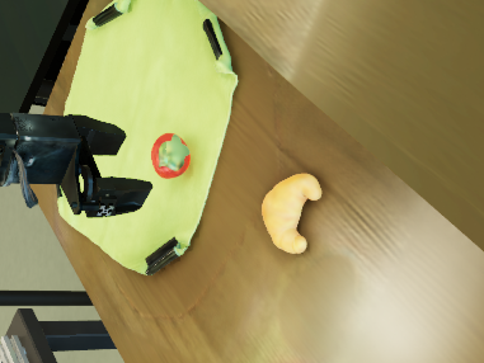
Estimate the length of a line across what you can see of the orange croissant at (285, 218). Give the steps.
Actual span: about 6.1 cm
Endpoints: (277, 247), (299, 173)
Span in the image = sqrt((299 - 277)^2 + (247 - 173)^2) = 77 px
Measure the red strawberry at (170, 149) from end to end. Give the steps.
Actual span: about 4.3 cm
Endpoints: (170, 133), (170, 178)
Span in the image = 178 - 133 = 45 px
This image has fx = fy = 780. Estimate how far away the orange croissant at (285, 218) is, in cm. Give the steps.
Depth = focal length * actual span / span in the image = 780 * 6.1 / 77 = 61.8 cm
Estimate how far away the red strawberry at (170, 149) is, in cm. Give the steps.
Depth = focal length * actual span / span in the image = 780 * 4.3 / 45 = 74.5 cm
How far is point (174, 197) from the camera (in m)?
0.763
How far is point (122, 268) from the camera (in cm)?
82.2
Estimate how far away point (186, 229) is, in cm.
73.9
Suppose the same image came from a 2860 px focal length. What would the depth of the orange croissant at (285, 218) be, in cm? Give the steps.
Depth = focal length * actual span / span in the image = 2860 * 6.1 / 77 = 226.6 cm
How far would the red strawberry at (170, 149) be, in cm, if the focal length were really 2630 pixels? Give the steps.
Depth = focal length * actual span / span in the image = 2630 * 4.3 / 45 = 251.3 cm
